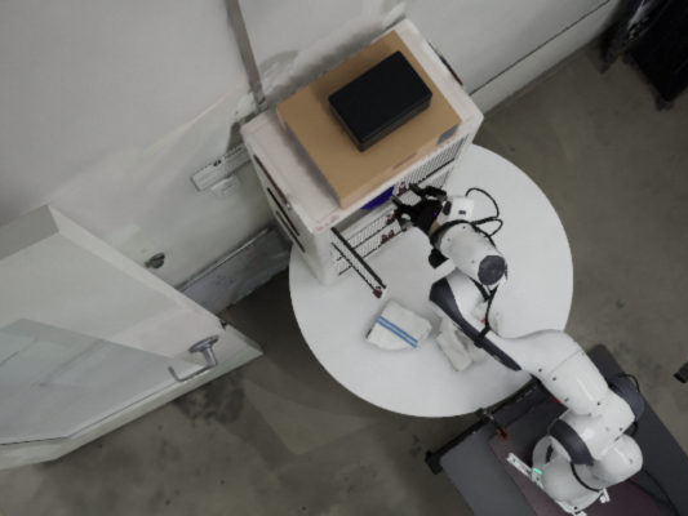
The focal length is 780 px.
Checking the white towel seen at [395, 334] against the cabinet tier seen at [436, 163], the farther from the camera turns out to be the white towel.
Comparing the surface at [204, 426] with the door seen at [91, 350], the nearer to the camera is the door seen at [91, 350].
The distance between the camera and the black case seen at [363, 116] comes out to 1.57 meters.
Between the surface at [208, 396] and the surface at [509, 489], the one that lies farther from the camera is the surface at [208, 396].
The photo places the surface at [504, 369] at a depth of 2.45 meters.
